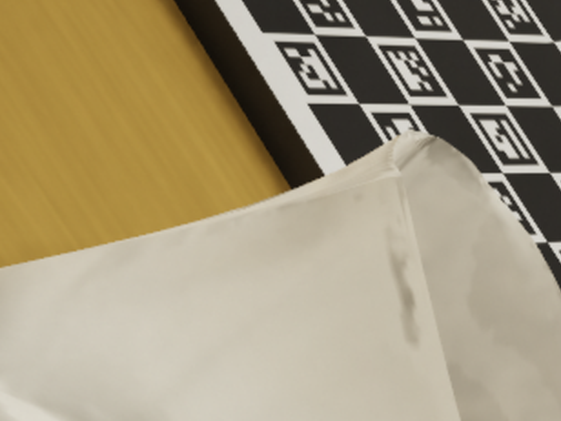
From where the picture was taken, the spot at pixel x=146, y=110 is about 869 mm away.
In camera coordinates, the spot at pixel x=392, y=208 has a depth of 655 mm.
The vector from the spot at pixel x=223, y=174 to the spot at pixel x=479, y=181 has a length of 135 mm.
